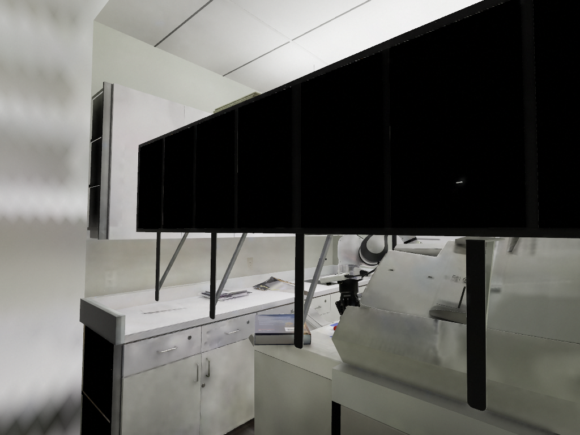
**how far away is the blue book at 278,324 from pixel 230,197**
50.7 centimetres

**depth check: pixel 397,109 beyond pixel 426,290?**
no

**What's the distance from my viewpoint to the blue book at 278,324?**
118.7 centimetres

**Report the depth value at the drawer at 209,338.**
199.8 centimetres

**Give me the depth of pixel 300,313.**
83.0 centimetres

